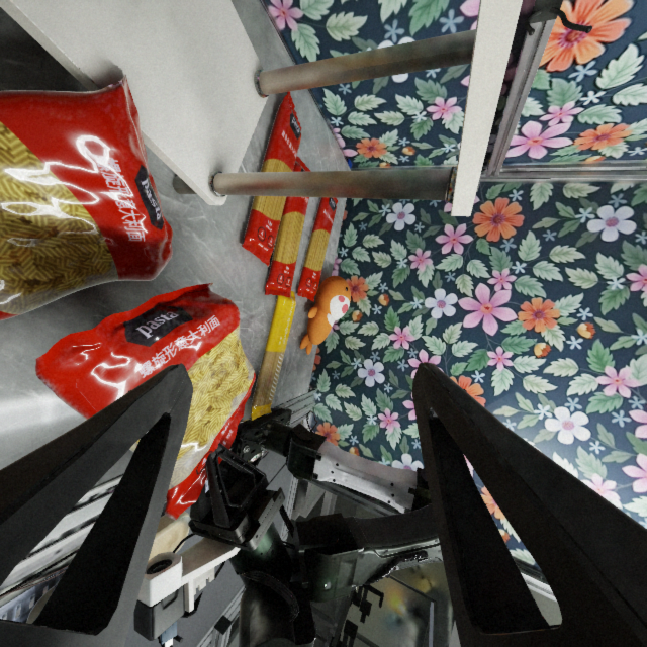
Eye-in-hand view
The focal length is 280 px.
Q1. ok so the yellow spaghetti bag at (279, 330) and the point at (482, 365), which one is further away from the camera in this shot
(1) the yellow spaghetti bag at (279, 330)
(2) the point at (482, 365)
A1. 2

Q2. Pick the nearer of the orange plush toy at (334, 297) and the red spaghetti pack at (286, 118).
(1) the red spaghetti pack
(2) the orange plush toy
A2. 1

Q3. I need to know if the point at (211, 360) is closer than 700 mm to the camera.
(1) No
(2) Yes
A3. 2

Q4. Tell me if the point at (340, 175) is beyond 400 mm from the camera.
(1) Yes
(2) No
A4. 2

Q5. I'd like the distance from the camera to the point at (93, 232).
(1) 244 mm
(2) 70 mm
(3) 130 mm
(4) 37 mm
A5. 1

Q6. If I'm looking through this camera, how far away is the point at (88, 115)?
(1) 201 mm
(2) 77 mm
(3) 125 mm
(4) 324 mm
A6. 1

